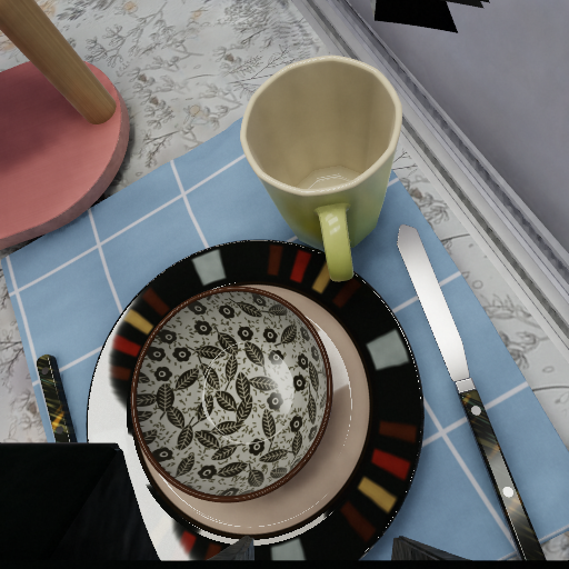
Of the point at x=403, y=262 and the point at x=252, y=77, which one is farther from the camera?

The point at x=252, y=77.

What's the extra depth of the yellow green mug located at x=332, y=183 beyond the dark handled utensil located at x=526, y=529?

3.4 in.

For the log: distance between the yellow green mug located at x=332, y=183 and the dark handled utensil located at x=526, y=529?

9.8 in.

Compute the depth of the point at x=516, y=499 in camera coordinates.

9.5 in.

